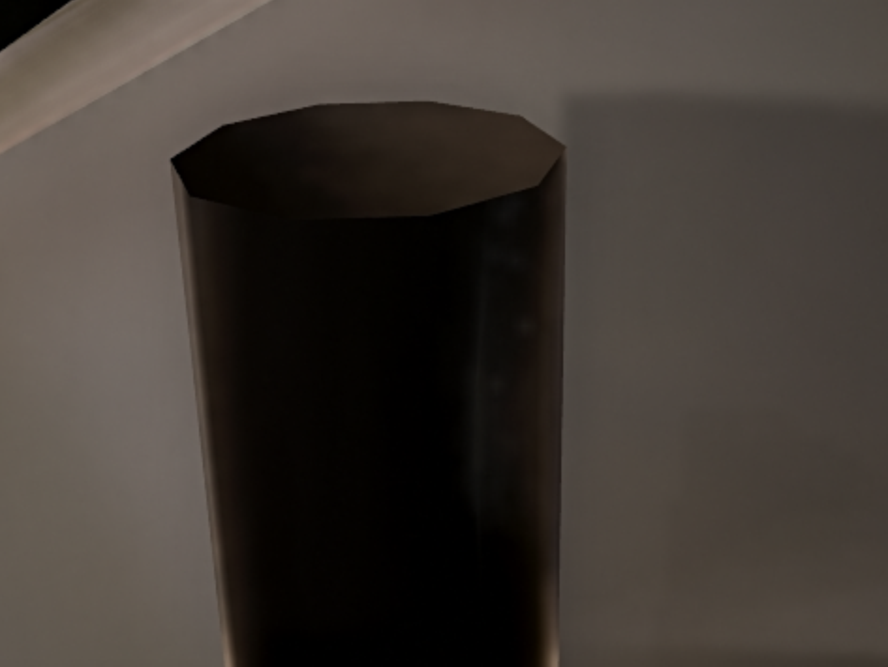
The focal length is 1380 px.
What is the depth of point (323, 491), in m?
0.100
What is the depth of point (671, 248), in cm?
13.7
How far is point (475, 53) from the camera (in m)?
0.130
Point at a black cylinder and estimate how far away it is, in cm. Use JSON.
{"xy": [383, 431], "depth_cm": 9.8}
